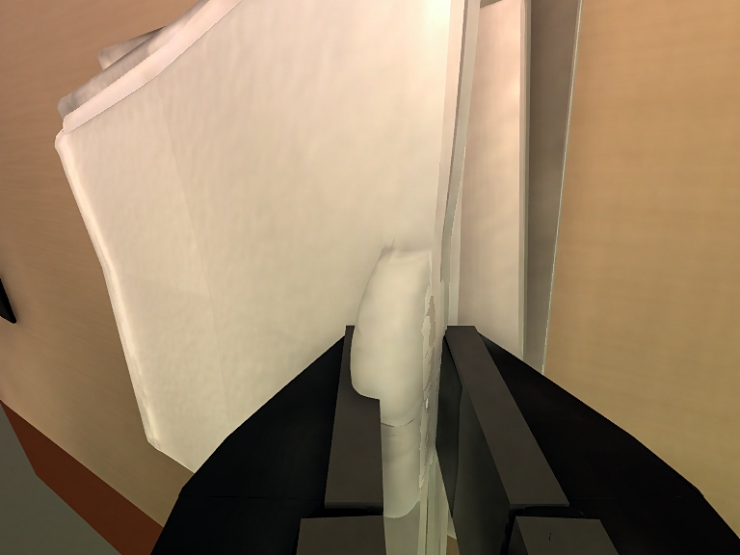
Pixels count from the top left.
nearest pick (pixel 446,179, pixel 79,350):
Pixel 446,179
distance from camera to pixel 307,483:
0.041 meters
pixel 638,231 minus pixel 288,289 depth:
0.030 meters
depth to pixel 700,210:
0.103 meters
